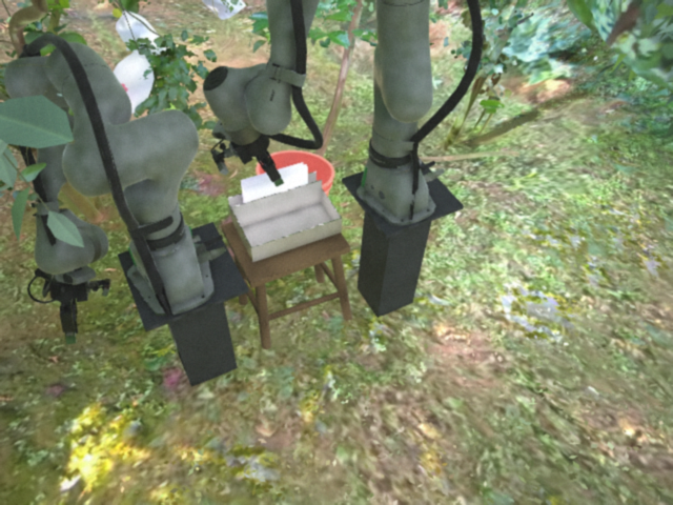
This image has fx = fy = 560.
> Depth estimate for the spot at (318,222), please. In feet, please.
Roughly 5.3 ft
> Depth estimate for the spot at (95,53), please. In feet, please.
Roughly 3.8 ft
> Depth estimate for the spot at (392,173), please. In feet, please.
Roughly 4.6 ft
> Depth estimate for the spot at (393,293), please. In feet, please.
Roughly 5.7 ft
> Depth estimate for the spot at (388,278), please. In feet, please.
Roughly 5.5 ft
